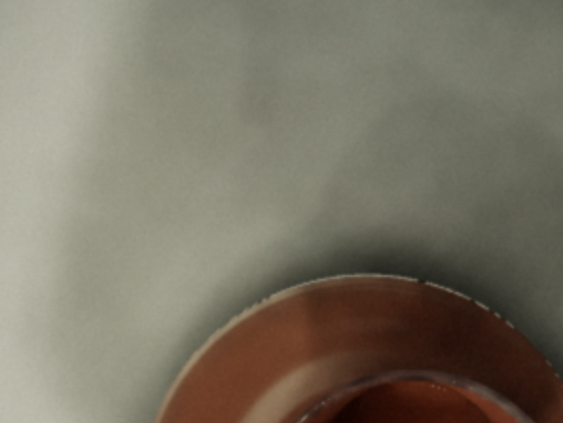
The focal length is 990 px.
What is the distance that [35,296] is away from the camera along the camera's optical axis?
0.234m

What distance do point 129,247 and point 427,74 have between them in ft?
0.257

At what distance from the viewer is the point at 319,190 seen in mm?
227

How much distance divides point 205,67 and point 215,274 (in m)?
0.047

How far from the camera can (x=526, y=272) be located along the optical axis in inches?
8.70

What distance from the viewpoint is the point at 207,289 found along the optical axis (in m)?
0.229

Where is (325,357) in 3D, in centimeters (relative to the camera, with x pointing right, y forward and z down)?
(1.0, 22.0, 3.2)

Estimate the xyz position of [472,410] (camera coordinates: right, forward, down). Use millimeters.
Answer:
(42, 213, 44)

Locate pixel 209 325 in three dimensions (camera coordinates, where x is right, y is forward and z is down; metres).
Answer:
(-0.016, 0.229, 0.026)

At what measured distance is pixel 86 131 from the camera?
23.3 centimetres

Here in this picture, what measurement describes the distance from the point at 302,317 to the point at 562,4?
91mm

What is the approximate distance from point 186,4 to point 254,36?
0.056ft

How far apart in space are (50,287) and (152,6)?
68 mm

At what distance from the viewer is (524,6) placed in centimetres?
22.2

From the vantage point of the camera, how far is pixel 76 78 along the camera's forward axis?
0.765 ft

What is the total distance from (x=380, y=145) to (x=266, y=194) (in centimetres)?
2.8

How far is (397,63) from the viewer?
22.5 cm

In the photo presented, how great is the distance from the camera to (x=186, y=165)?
0.755 feet
